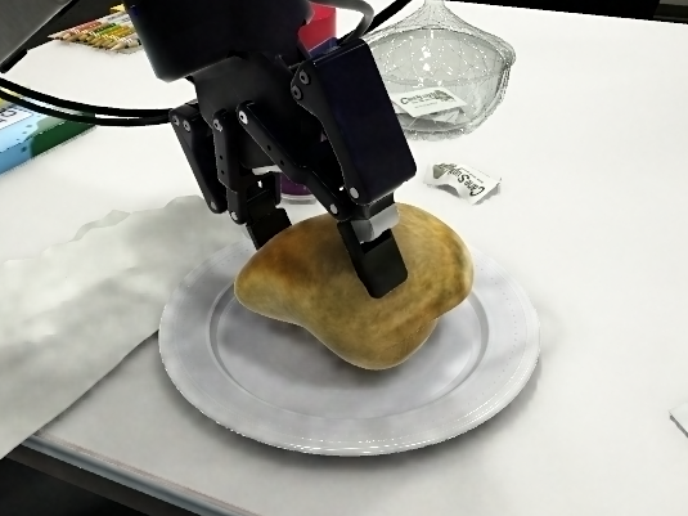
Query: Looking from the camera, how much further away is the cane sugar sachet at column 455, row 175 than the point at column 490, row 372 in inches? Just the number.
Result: 6.4
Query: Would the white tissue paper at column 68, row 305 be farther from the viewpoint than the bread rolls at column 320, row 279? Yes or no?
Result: Yes
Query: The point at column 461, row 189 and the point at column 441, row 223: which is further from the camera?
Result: point at column 461, row 189
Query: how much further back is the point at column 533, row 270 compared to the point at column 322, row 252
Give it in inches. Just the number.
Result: 4.2
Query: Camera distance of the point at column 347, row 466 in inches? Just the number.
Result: 12.6
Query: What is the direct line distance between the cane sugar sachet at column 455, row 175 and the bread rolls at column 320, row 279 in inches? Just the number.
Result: 8.5
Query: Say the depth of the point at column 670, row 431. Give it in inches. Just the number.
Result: 13.2
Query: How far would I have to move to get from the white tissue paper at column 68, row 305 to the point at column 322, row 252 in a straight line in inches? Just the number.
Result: 6.3
